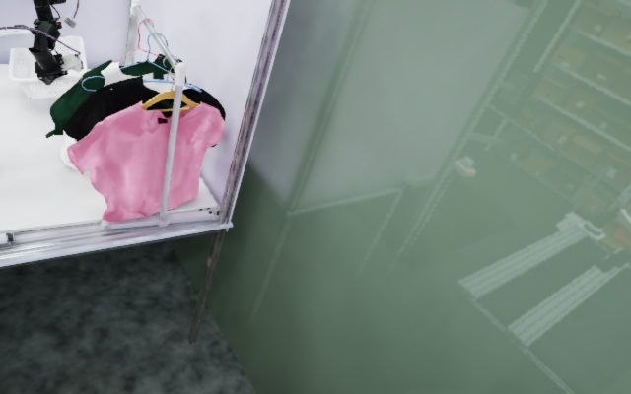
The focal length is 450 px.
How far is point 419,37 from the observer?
1.10 metres

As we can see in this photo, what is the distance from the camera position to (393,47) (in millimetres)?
1163

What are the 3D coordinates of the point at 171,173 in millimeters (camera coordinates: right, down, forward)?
(-466, -75, 1454)

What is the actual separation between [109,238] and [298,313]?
2.278 ft

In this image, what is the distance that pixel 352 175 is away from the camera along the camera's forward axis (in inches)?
52.79

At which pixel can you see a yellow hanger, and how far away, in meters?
(168, 94), 1.326 meters

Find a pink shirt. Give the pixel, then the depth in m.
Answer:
(124, 156), 1.332 m

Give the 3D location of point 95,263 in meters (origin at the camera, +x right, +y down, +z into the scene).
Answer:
(-1.099, 0.332, 2.249)

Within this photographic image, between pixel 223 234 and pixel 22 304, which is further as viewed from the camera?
pixel 22 304

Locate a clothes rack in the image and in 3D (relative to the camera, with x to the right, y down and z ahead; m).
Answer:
(204, 215), at (-0.400, 0.066, 1.629)

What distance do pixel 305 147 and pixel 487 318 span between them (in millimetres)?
764

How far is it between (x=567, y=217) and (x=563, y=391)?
372mm

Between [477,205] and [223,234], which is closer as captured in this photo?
[477,205]

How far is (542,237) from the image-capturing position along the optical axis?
935 mm

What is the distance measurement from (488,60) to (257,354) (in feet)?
4.88

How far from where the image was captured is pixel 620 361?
0.85 m

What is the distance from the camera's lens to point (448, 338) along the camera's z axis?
1152 millimetres

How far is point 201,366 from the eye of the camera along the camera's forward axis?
1.99 m

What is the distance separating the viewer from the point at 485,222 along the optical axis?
1.03 meters

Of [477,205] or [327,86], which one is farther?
[327,86]
